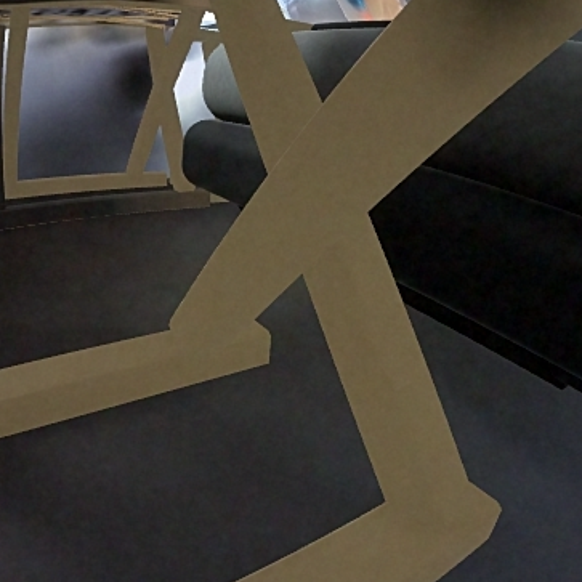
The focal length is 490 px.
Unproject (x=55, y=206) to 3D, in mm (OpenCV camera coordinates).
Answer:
(-250, -93, 479)

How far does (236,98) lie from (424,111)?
1.068ft

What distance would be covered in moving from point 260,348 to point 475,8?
7.75 inches

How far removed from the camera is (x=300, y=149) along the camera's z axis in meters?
0.133

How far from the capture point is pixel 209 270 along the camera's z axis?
191mm

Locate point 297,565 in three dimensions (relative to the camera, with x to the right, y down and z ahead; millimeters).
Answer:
(0, 76, 122)

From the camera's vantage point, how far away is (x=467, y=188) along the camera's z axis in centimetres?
23.0

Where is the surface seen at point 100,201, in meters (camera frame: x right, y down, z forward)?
(-0.208, -0.099, 0.506)

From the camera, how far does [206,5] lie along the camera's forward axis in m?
0.449

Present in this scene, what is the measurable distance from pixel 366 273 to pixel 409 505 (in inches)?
2.94

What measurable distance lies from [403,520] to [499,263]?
123mm

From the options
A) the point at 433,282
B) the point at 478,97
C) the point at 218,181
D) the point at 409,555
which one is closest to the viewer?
the point at 478,97

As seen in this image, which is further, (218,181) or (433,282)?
(218,181)

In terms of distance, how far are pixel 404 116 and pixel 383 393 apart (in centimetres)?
8.1

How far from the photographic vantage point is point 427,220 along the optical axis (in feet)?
0.780

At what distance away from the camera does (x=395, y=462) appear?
0.144 meters

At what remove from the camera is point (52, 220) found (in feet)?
1.577

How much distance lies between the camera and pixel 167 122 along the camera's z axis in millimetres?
573

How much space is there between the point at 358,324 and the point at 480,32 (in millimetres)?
92

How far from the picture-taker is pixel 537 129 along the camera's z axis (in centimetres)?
18.6

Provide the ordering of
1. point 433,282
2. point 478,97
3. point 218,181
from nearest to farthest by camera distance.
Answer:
point 478,97 → point 433,282 → point 218,181

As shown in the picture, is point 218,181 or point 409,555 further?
point 218,181

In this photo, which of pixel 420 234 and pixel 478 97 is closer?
pixel 478 97
